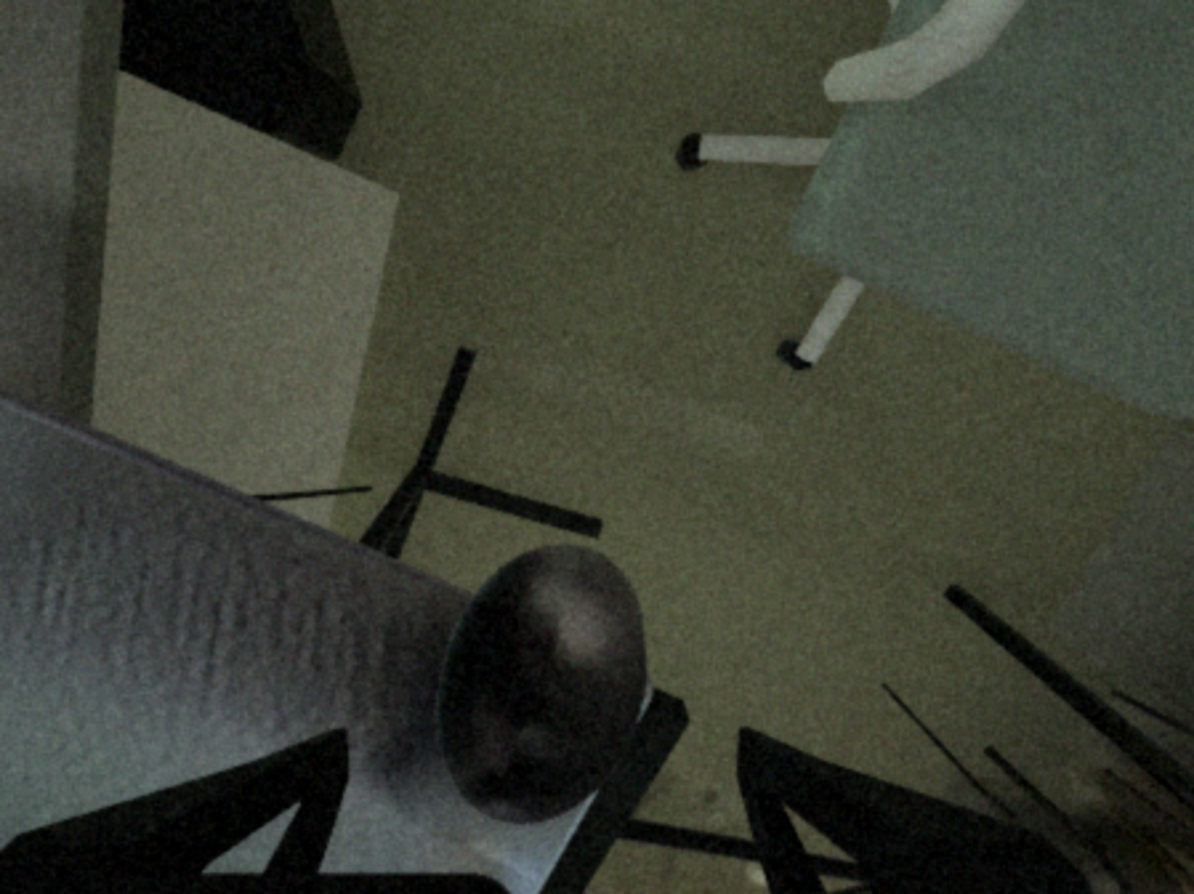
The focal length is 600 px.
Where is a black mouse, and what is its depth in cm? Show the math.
Position in the image: (543, 615)
Opposite edges: (541, 548), (541, 822)
Size in the image = 822 - 548 = 274 px
Actual size ≈ 8.5 cm
Depth = focal length × actual size / size in the image = 600 × 8.5 / 274 = 18.6 cm
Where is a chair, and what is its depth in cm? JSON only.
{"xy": [1144, 176], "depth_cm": 53.0}
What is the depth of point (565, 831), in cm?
22.4
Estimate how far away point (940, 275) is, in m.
0.555
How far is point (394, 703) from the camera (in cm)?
21.2
